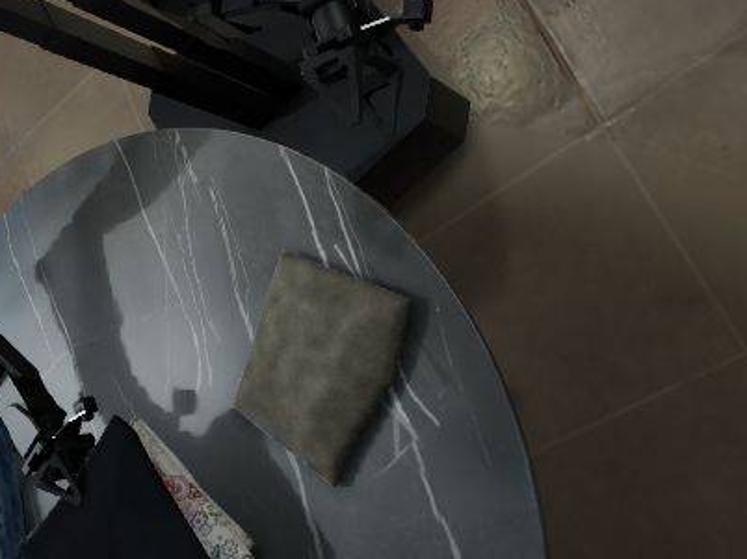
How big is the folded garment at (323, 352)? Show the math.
True size ~ 24.9 cm
Opposite edges: (287, 449), (352, 276)
Size in pixels = sqrt((352 - 287)**2 + (449 - 276)**2) = 185 px
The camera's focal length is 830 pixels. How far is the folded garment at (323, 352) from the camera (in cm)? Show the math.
Distance = focal length * true size / size in pixels = 830 * 24.9 / 185 = 111.7 cm
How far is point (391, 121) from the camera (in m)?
0.950
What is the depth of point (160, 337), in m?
1.292
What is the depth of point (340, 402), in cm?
106.2
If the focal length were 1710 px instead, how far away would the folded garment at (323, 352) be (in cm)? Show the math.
Distance = focal length * true size / size in pixels = 1710 * 24.9 / 185 = 230.2 cm
